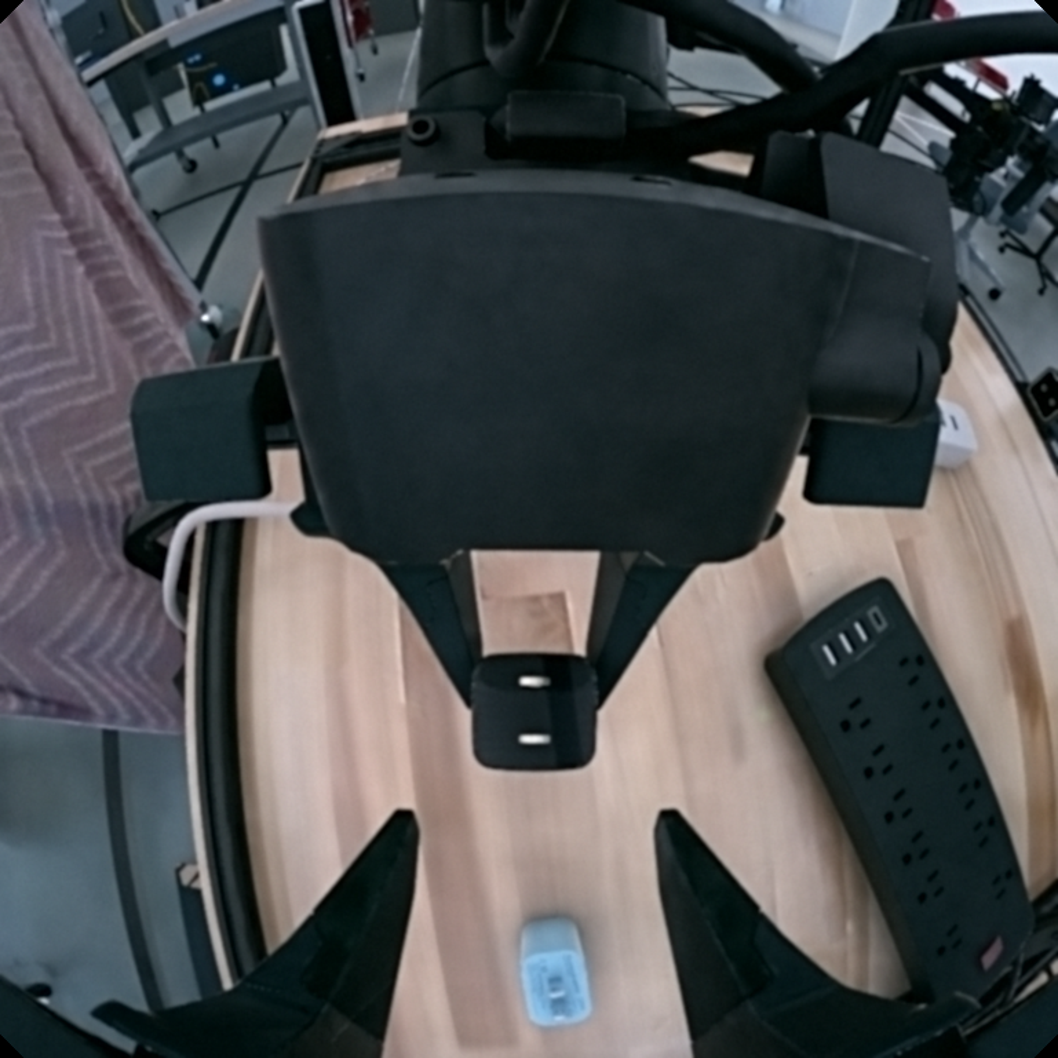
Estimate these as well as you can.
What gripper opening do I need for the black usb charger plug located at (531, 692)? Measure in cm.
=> 3.1 centimetres
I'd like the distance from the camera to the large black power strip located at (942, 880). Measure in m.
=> 0.160 metres
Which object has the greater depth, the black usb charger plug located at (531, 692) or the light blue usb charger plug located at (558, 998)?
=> The light blue usb charger plug
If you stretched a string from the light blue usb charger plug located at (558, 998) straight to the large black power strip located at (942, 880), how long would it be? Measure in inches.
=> 8.4 inches
